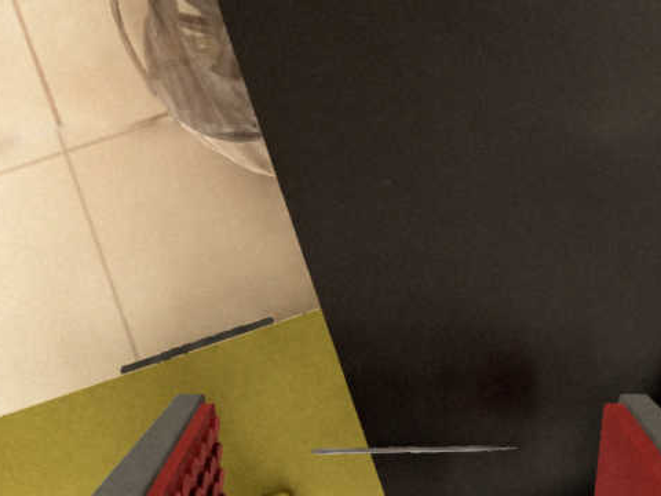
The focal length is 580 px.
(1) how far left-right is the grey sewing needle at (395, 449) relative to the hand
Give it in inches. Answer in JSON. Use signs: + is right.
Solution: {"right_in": -0.1}
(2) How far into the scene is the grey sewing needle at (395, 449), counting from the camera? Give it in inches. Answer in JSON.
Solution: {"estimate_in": 5.0}
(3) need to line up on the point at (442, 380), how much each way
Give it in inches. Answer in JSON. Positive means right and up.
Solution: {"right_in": 0.3, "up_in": 0.0}
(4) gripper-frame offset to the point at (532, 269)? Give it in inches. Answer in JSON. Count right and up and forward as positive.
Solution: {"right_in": 1.1, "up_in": 0.9, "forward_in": 1.1}
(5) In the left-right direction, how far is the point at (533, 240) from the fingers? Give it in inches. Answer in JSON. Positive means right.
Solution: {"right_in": 1.1}
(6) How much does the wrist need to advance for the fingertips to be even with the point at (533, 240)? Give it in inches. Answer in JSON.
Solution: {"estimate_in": 1.2}
